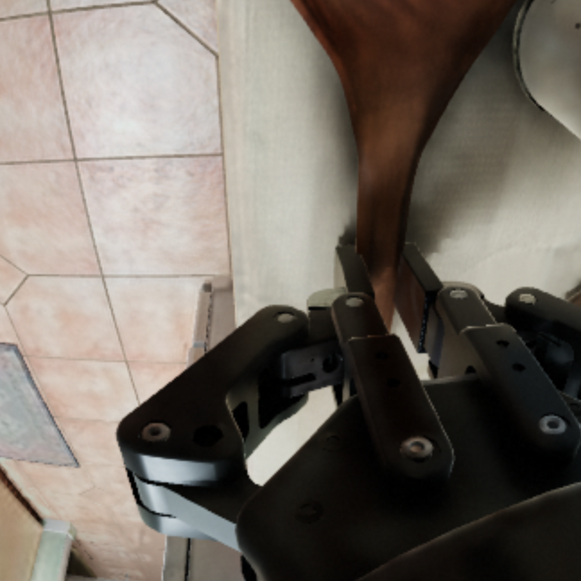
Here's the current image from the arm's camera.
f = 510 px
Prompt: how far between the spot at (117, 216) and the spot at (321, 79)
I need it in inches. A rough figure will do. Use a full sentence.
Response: The spot at (321, 79) lies at a distance from the spot at (117, 216) of about 47 in.

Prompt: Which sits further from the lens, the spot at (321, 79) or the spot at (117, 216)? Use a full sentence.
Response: In terms of distance to the camera, between the spot at (117, 216) and the spot at (321, 79) the larger belongs to the spot at (117, 216).

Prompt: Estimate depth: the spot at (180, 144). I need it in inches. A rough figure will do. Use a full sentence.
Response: As far as I can tell, the spot at (180, 144) is 44 in from the camera.

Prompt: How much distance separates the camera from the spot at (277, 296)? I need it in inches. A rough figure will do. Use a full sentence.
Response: The camera is separated from the spot at (277, 296) by 7 in.

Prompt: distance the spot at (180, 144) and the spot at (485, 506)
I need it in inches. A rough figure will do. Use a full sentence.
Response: The spot at (180, 144) and the spot at (485, 506) are 45 in apart.

